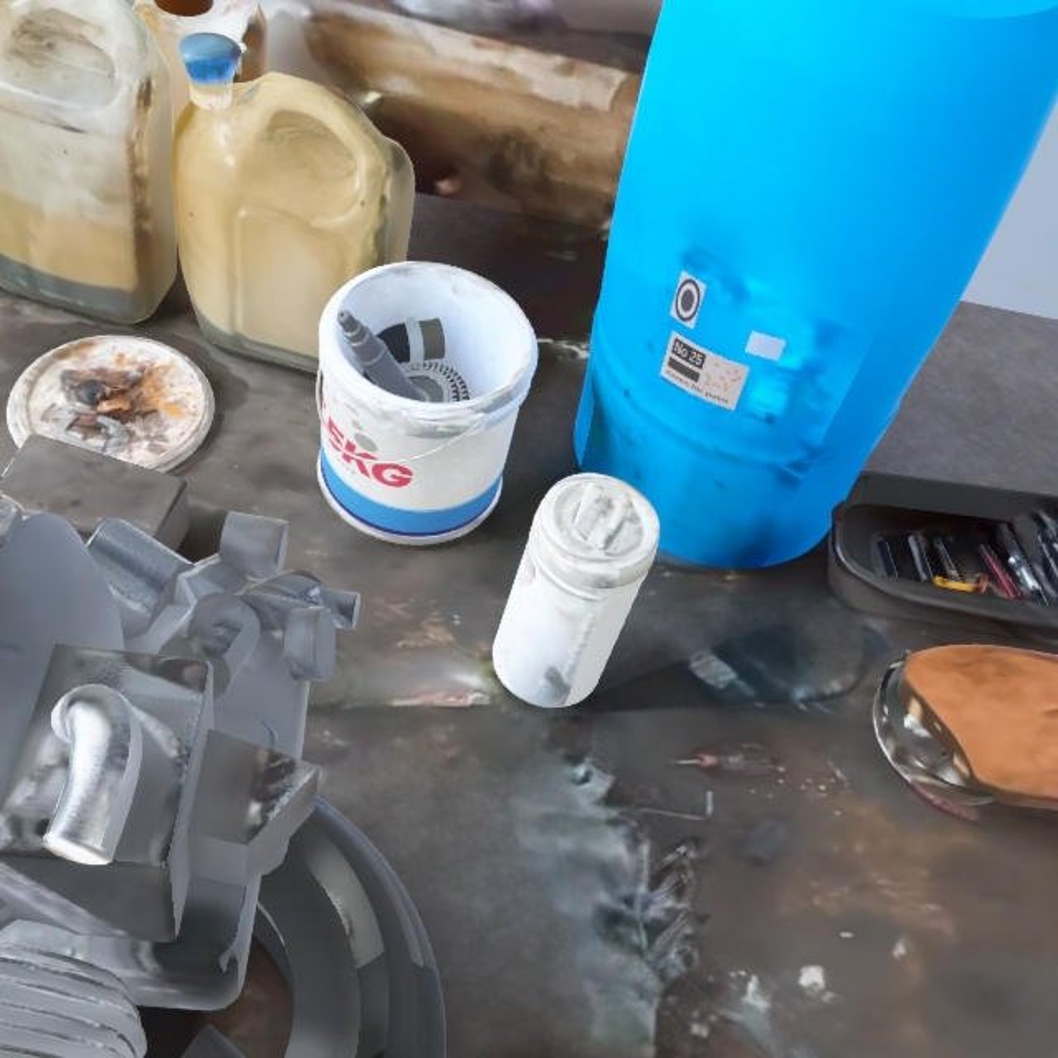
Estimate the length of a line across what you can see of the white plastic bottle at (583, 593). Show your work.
True span ≈ 9.4 cm
Edges: (517, 572), (629, 609)
Apparent span = sqrt((629 - 517)^2 + (609 - 572)^2) = 118 px
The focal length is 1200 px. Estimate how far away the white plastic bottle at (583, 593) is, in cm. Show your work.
Distance = focal length * true span / apparent span = 1200 * 9.4 / 118 = 95.6 cm
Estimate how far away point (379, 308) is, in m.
1.084
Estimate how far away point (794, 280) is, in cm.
89.6
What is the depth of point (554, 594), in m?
0.918
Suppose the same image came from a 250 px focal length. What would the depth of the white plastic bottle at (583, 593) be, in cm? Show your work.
Distance = focal length * true span / apparent span = 250 * 9.4 / 118 = 19.9 cm
